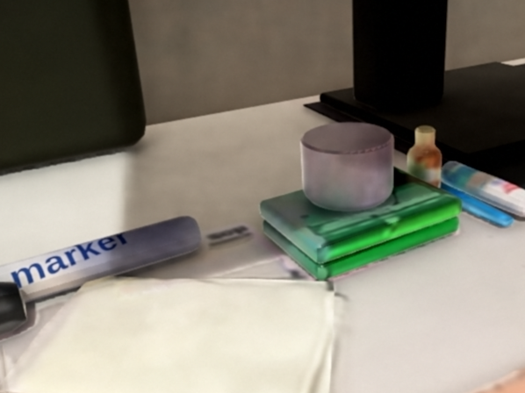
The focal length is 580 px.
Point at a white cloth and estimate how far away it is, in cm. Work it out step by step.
Pixel: (130, 321)
Opposite edges: (31, 342), (330, 348)
Apparent size = √((330 - 31)² + (348 - 342)²) = 299 px
True size ≈ 11.0 cm
Distance = focal length · true size / apparent size = 580 · 11.0 / 299 = 21.3 cm
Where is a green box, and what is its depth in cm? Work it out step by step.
Pixel: (436, 211)
Opposite edges: (277, 244), (454, 194)
Apparent size = √((454 - 277)² + (244 - 194)²) = 184 px
True size ≈ 8.9 cm
Distance = focal length · true size / apparent size = 580 · 8.9 / 184 = 28.1 cm
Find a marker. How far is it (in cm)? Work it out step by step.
Pixel: (82, 267)
Opposite edges: (46, 252), (57, 292)
Apparent size = √((57 - 46)² + (292 - 252)²) = 41 px
True size ≈ 1.8 cm
Distance = focal length · true size / apparent size = 580 · 1.8 / 41 = 25.5 cm
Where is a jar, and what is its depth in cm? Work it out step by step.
Pixel: (355, 160)
Opposite edges: (302, 167), (393, 167)
Apparent size = 393 - 302 = 91 px
True size ≈ 4.2 cm
Distance = focal length · true size / apparent size = 580 · 4.2 / 91 = 26.8 cm
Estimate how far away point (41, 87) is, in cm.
37.3
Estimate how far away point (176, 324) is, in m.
0.220
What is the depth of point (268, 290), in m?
0.241
